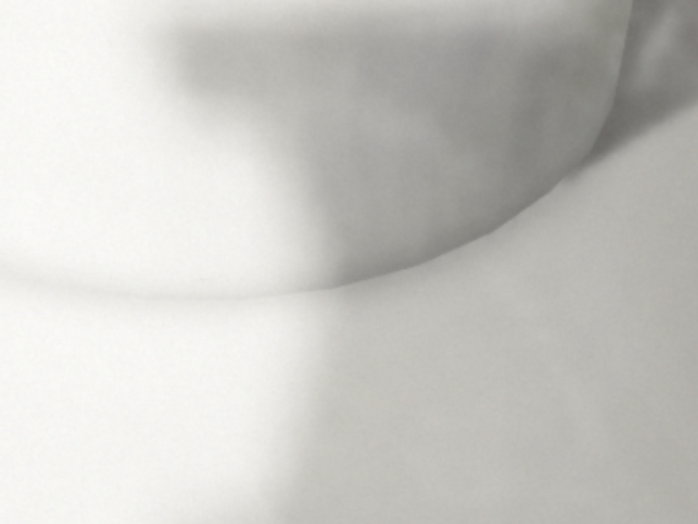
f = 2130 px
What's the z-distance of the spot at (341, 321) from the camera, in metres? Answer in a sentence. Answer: The range from the camera to the spot at (341, 321) is 0.084 m.
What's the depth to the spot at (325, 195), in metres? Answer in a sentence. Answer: The spot at (325, 195) lies at roughly 0.082 m from the camera.
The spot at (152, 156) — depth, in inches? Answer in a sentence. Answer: In camera coordinates, the spot at (152, 156) has a depth of 3.1 in.
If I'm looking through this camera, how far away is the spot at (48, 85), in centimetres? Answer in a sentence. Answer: From the lens, the spot at (48, 85) is about 7.8 cm away.
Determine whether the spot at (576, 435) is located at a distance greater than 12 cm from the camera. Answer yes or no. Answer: No
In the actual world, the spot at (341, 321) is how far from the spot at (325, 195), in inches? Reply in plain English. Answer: Straight-line distance, the spot at (341, 321) to the spot at (325, 195): 0.2 in.
